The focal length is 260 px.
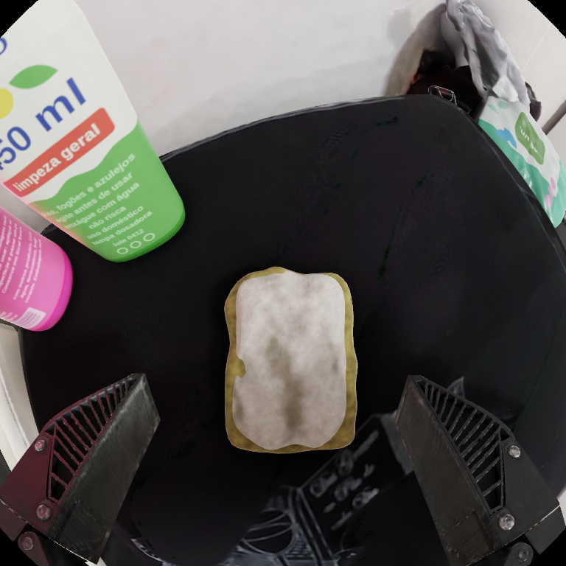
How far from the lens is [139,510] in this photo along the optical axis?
10.4 cm

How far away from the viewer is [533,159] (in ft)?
0.72

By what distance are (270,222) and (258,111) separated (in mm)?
202

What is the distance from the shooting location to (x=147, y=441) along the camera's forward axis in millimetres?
77

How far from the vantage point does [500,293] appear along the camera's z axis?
146 millimetres

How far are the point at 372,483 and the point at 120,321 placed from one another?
0.18 m

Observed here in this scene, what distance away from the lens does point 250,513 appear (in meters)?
0.11

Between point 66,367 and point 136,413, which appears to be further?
point 66,367

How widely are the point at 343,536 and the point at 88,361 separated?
0.20 m

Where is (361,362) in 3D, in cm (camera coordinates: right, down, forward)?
(4.4, 4.5, 13.6)

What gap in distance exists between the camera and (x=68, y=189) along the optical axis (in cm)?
7.9

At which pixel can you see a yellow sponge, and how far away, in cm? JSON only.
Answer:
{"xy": [313, 326], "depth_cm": 11.6}

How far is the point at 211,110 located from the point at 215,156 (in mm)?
115

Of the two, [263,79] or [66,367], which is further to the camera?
[263,79]

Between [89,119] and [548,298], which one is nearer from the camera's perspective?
[89,119]

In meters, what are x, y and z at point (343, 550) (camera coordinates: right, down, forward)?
(0.039, 0.170, 0.097)

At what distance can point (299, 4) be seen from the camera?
0.14 meters

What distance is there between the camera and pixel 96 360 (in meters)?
0.14
